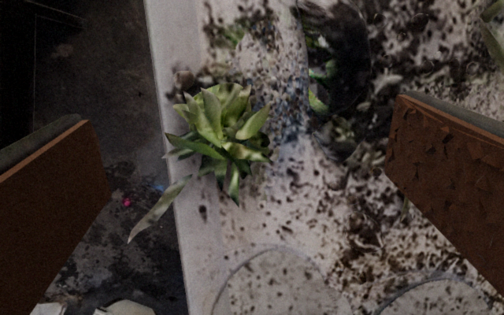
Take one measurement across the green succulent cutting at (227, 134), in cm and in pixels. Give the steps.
Actual size ≈ 6.3 cm
Edges: (179, 104), (271, 162)
Size in pixels = √((271 - 179)² + (162 - 104)²) = 109 px
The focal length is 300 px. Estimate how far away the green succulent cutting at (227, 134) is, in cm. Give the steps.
Depth = focal length × actual size / size in pixels = 300 × 6.3 / 109 = 17.3 cm
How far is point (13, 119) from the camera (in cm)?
67.5
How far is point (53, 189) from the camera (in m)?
0.064
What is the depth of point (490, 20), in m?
0.197
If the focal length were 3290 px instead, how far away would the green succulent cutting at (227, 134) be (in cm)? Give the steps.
Depth = focal length × actual size / size in pixels = 3290 × 6.3 / 109 = 190.2 cm
